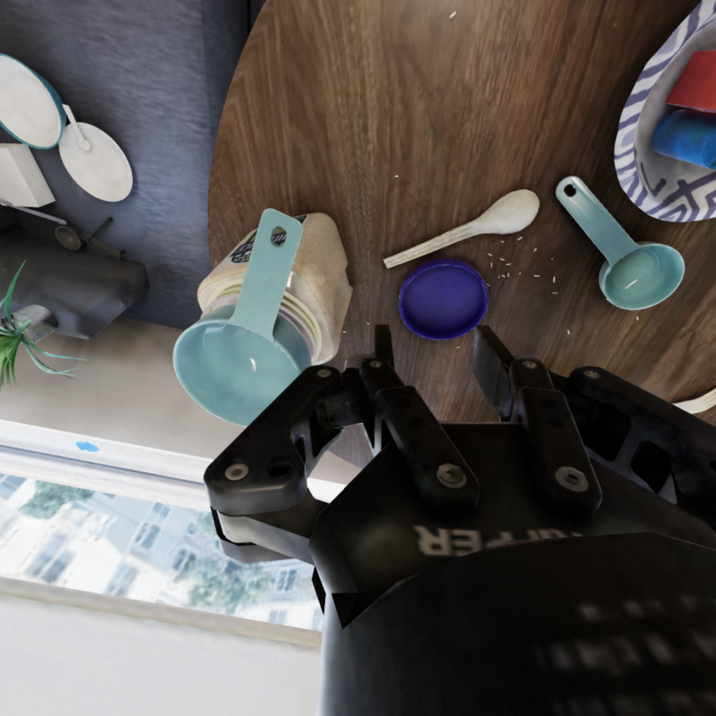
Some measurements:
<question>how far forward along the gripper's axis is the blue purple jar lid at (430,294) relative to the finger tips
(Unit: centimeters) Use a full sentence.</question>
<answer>The blue purple jar lid at (430,294) lies ahead of the gripper tips, along the gripper axis, by 21.6 cm.</answer>
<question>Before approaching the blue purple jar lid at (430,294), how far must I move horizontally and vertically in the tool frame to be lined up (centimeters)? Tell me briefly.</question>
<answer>You'd move 3.9 cm to the right and 4.0 cm down.</answer>
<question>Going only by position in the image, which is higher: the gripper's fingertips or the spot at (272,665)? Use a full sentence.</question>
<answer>In the image, the gripper's fingertips appear higher than the spot at (272,665).</answer>
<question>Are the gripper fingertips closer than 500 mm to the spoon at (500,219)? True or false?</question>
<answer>true</answer>
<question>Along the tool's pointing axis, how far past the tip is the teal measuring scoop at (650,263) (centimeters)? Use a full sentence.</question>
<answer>For the fingertips to be even with the teal measuring scoop at (650,263), the arm must advance 18.7 cm.</answer>
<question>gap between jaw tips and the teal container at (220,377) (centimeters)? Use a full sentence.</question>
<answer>Measured at the fingertips, my distance to the teal container at (220,377) is 17.7 cm.</answer>
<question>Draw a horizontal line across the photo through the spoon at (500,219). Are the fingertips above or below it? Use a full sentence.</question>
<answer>The fingertips appear below the spoon at (500,219) in the photo.</answer>
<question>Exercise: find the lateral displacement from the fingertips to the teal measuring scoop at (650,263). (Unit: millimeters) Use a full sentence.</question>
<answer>The horizontal offset in the image from the tool tip to the teal measuring scoop at (650,263) is 239 mm to the right.</answer>
